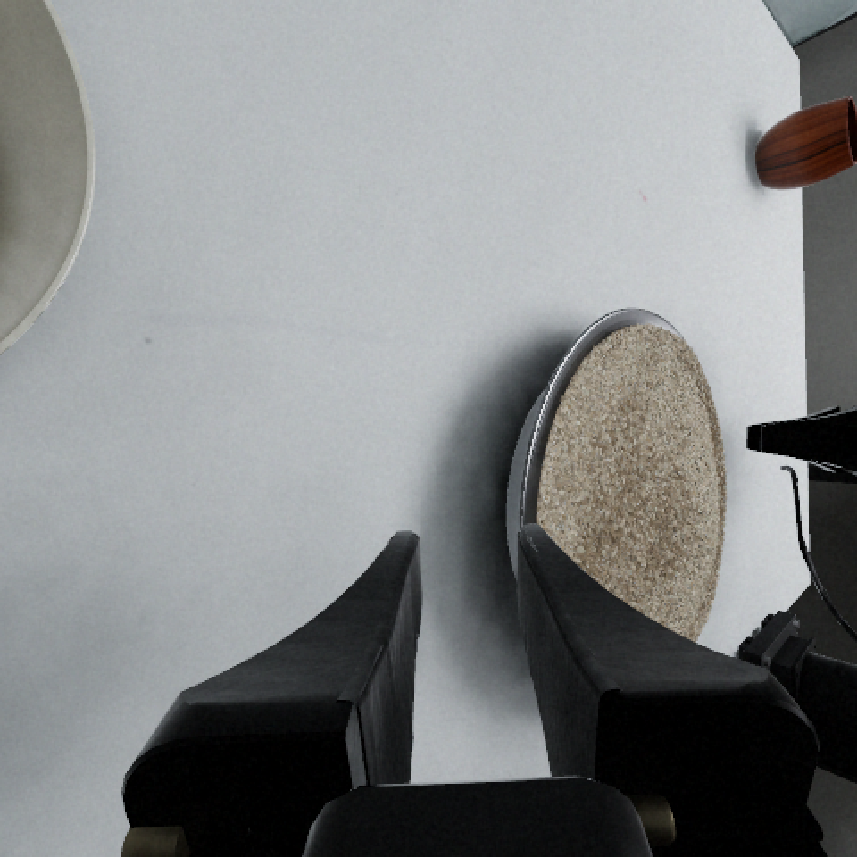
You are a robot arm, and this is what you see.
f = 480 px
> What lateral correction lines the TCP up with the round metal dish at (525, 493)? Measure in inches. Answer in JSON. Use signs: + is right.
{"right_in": 1.0}
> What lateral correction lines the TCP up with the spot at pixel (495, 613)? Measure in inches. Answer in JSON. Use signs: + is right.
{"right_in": 0.6}
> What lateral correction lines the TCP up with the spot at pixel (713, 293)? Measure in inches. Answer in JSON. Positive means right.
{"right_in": 9.2}
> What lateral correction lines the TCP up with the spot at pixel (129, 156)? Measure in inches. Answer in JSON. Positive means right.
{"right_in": -4.0}
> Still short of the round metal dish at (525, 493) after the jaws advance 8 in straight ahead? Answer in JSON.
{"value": false}
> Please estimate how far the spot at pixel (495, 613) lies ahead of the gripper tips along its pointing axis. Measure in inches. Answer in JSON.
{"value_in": 4.0}
